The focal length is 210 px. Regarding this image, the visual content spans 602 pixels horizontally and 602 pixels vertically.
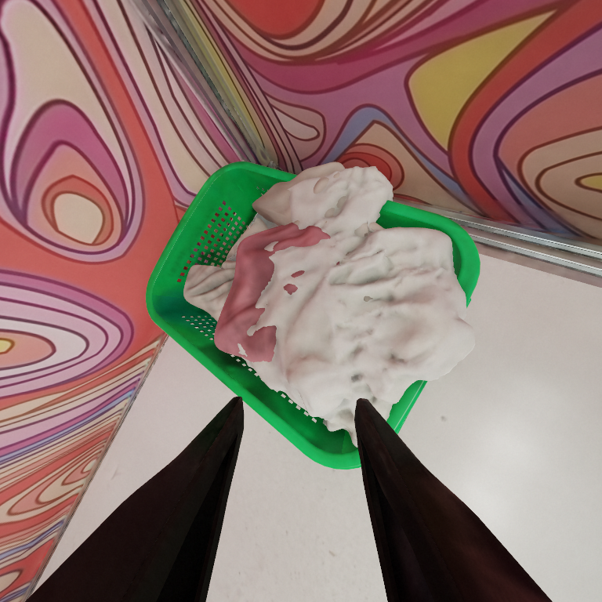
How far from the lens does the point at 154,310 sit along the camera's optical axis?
0.297 m

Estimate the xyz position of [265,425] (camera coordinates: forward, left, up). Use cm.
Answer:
(31.8, 5.4, -18.8)

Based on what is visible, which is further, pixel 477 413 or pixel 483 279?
pixel 483 279

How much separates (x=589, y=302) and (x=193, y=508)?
390mm

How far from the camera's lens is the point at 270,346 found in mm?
207

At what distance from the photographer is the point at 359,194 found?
0.703 feet

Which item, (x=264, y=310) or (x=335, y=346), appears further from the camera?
(x=264, y=310)

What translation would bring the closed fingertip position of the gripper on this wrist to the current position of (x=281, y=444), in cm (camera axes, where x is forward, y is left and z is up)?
(21.0, 2.7, -15.8)

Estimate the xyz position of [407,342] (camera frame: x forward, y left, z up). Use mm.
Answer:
(160, -81, -31)

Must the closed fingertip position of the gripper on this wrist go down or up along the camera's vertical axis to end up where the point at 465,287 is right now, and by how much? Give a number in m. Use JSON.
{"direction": "up", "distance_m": 0.062}

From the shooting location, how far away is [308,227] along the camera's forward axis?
0.730ft

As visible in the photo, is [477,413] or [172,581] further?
[477,413]

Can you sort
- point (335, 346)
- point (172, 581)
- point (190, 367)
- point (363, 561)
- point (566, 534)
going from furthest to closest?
point (190, 367)
point (363, 561)
point (566, 534)
point (335, 346)
point (172, 581)

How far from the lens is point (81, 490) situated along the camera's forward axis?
0.426 metres

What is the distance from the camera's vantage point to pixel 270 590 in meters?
0.273

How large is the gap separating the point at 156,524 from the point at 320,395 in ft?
0.444

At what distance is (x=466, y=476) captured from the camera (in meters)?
0.235

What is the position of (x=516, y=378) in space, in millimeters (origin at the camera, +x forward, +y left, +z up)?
(238, -243, -87)

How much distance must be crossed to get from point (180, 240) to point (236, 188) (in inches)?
4.64

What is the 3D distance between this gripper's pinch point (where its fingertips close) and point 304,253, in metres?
0.147

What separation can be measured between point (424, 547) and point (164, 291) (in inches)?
14.48

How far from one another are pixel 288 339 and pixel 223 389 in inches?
9.15

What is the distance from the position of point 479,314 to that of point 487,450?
15.2 cm

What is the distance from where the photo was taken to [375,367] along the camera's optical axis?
6.51 inches

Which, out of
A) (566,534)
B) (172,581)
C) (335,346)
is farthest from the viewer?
(566,534)

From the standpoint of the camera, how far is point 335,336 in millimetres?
179

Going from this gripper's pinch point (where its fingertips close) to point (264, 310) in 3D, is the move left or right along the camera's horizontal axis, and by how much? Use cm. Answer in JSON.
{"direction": "left", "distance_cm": 3.6}
